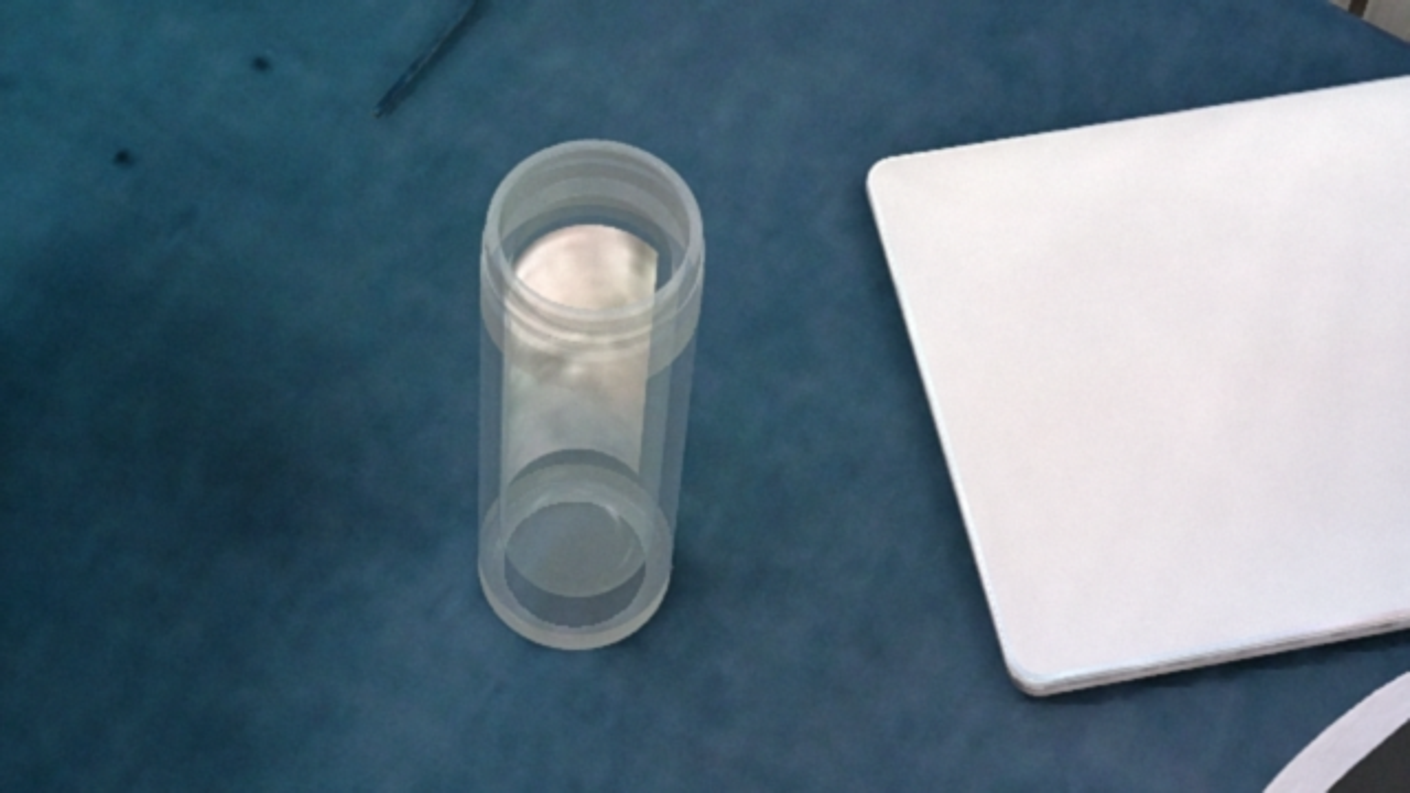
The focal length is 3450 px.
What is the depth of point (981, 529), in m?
1.118
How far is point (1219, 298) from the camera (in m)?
1.168
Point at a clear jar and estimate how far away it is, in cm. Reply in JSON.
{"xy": [573, 483], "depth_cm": 101.1}
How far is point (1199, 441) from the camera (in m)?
1.138
